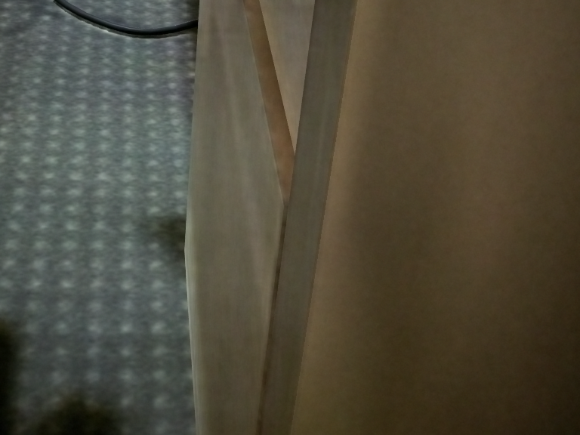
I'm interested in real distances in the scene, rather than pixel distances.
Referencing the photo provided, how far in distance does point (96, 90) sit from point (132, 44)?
12.1 cm

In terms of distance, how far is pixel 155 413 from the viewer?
742mm

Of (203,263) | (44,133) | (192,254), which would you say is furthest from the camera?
(44,133)

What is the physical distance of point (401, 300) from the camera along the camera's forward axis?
264mm

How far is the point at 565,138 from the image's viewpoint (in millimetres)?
239

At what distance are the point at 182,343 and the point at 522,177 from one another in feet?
1.93

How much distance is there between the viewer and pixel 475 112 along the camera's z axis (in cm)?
23.2

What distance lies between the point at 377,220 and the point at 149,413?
52.9cm

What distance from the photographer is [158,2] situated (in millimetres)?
1323

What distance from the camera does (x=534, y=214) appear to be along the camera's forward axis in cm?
25.2

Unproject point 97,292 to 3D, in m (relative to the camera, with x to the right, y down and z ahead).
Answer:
(-0.160, 0.062, 0.844)

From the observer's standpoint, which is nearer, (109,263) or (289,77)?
(289,77)

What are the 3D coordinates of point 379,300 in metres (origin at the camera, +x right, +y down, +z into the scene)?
(0.023, 0.021, 0.263)

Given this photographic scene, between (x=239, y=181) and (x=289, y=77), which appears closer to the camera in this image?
(x=289, y=77)

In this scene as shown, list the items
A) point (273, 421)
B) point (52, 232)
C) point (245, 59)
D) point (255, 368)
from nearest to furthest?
1. point (273, 421)
2. point (255, 368)
3. point (245, 59)
4. point (52, 232)

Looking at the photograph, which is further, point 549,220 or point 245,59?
point 245,59

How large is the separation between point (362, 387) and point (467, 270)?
4.7 cm

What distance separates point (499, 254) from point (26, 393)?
0.56 m

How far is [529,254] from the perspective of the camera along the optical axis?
25.9cm

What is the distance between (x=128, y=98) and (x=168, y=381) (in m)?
0.43

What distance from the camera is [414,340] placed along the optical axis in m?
0.27

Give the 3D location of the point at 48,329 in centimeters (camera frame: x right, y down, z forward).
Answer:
(-19.0, 8.8, 80.2)

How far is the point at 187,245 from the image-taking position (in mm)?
764
